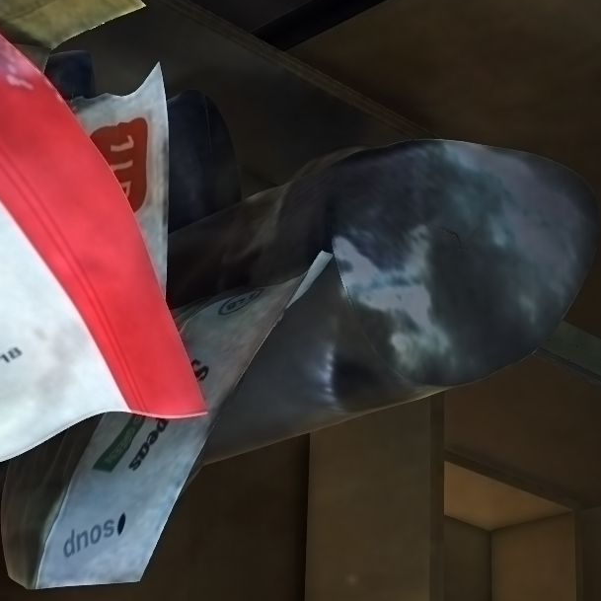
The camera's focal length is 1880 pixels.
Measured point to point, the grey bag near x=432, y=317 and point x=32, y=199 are 25 centimeters apart.
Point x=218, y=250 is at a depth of 82 centimeters.
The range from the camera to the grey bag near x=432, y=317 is 78 centimeters.
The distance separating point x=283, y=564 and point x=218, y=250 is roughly 23 centimeters.
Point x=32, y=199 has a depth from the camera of 57 centimeters.
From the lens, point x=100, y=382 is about 61 centimeters away.
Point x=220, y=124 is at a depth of 92 centimeters.
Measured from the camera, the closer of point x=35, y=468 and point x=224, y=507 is point x=35, y=468.
